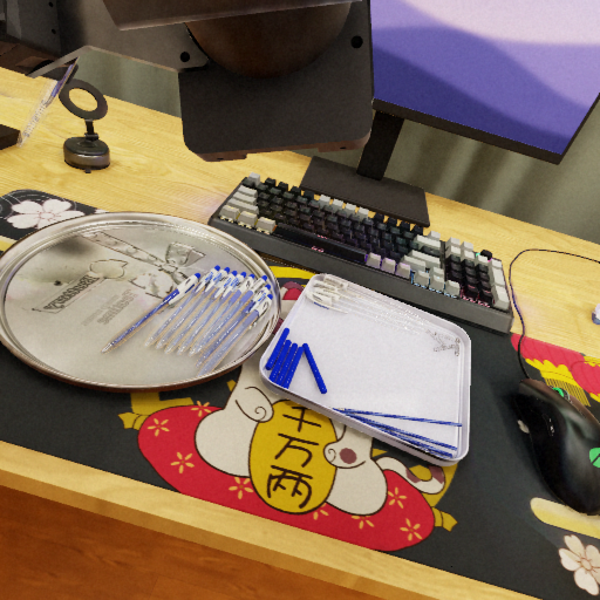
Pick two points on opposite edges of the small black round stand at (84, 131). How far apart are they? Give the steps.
True size ~ 12.8 cm
Opposite edges: (81, 79), (88, 173)
Size in the image = sqrt((88 - 81)**2 + (173 - 79)**2) = 94 px
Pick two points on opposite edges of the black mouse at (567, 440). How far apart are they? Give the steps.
True size ~ 11.2 cm
Opposite edges: (548, 385), (593, 515)
Size in the image = sqrt((593 - 548)**2 + (515 - 385)**2) = 138 px
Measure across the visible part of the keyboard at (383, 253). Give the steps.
True size ~ 36.8 cm
Opposite edges: (223, 200), (509, 295)
Size in the image = sqrt((509 - 223)**2 + (295 - 200)**2) = 301 px
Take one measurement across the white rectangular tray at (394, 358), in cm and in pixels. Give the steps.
True size ~ 19.0 cm
Opposite edges: (282, 322), (469, 405)
Size in the image = sqrt((469 - 282)**2 + (405 - 322)**2) = 205 px
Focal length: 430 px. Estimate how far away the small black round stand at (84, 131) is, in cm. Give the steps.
Distance from the camera = focal length * true size / size in the image = 430 * 12.8 / 94 = 58.6 cm
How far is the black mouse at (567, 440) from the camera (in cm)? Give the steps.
Distance from the camera = focal length * true size / size in the image = 430 * 11.2 / 138 = 34.9 cm
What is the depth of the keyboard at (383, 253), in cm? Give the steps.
Distance from the camera = focal length * true size / size in the image = 430 * 36.8 / 301 = 52.6 cm
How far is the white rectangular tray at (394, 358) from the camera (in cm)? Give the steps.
Distance from the camera = focal length * true size / size in the image = 430 * 19.0 / 205 = 39.9 cm
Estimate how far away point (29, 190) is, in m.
0.510
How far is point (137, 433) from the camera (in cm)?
30.5
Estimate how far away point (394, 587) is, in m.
0.270
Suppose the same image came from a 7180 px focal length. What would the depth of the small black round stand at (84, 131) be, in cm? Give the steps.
Distance from the camera = focal length * true size / size in the image = 7180 * 12.8 / 94 = 977.7 cm
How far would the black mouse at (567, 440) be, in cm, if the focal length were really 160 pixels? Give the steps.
Distance from the camera = focal length * true size / size in the image = 160 * 11.2 / 138 = 13.0 cm
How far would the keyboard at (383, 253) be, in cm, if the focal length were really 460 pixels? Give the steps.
Distance from the camera = focal length * true size / size in the image = 460 * 36.8 / 301 = 56.2 cm
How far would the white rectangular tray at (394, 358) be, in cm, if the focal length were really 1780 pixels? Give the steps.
Distance from the camera = focal length * true size / size in the image = 1780 * 19.0 / 205 = 165.0 cm
